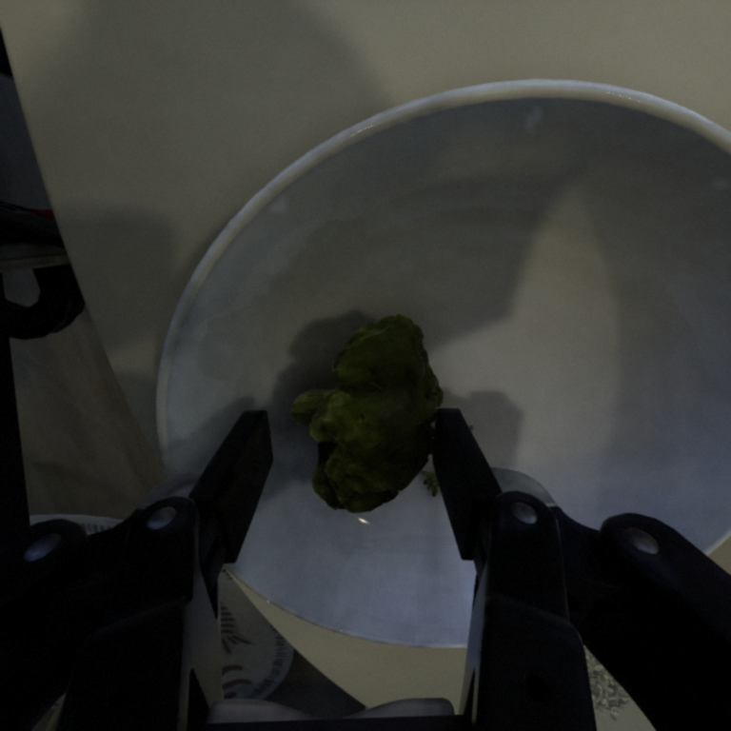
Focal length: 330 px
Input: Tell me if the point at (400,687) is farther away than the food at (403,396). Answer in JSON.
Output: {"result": true}
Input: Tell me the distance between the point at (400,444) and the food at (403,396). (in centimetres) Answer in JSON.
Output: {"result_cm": 1.5}
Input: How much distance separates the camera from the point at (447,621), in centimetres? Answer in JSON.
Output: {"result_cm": 13.7}
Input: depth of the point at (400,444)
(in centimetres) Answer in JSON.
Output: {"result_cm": 9.8}
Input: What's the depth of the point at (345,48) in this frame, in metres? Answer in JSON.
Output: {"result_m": 0.100}
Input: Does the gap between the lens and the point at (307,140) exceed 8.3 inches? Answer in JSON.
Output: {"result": false}
